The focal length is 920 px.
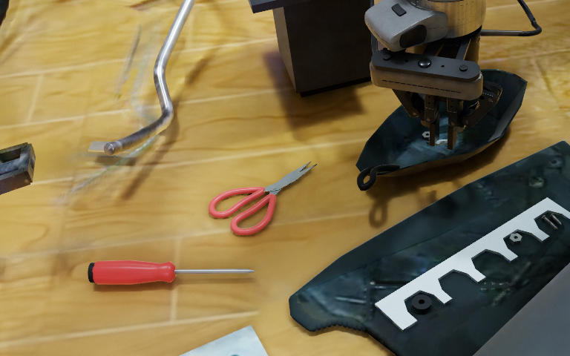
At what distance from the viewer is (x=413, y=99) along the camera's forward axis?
3.707 feet

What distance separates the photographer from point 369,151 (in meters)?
1.217

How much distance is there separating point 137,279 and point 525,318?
94.1 centimetres

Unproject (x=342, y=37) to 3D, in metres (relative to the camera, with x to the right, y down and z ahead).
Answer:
(0.083, -0.204, 1.328)

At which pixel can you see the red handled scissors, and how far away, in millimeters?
[258,193], 1219 millimeters

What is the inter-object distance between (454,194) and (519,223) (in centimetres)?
9.6

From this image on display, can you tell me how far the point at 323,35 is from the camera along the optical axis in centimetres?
132.0

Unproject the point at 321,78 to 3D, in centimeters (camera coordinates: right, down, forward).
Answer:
(5.5, -14.9, 136.4)

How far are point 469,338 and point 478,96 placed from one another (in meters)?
0.260

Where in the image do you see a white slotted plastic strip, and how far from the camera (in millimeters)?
[398,298], 1034 millimeters

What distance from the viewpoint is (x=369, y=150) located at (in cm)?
121.8

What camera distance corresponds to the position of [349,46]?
134.0cm

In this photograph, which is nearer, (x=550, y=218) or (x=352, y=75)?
(x=550, y=218)

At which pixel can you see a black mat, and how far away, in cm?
(382, 259), 109.0 cm

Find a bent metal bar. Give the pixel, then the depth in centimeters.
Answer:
(150, 133), 129.3 centimeters

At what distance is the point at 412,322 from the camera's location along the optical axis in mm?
1005

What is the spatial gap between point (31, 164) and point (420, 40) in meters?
0.484

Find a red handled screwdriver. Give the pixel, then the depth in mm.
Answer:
[143, 271], 1111 mm

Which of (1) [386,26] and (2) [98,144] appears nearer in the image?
(1) [386,26]

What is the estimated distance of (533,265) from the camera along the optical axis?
104.9 centimetres

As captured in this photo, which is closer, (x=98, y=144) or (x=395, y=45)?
(x=395, y=45)

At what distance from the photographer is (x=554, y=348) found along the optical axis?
0.632 ft
